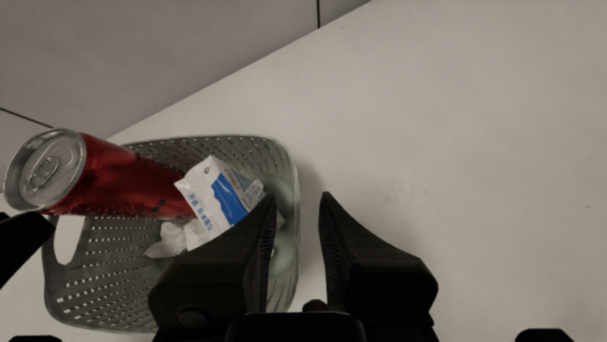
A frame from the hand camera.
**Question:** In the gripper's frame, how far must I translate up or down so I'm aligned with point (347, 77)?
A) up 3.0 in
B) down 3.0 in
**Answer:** A

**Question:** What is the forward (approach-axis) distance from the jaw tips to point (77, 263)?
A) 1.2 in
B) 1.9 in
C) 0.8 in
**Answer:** A

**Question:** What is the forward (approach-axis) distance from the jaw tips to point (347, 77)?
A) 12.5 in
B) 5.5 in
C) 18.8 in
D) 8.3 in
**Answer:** D

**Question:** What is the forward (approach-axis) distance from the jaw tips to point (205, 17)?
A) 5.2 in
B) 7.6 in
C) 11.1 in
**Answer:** B

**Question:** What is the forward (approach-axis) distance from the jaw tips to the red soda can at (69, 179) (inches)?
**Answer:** 0.3 in

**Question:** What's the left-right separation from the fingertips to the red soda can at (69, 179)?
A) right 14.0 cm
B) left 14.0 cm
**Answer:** B

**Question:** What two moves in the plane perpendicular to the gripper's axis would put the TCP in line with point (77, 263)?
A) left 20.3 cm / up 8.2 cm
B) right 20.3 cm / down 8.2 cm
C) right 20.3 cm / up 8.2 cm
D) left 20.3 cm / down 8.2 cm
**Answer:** D

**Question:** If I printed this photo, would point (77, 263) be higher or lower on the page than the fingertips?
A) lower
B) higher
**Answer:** A

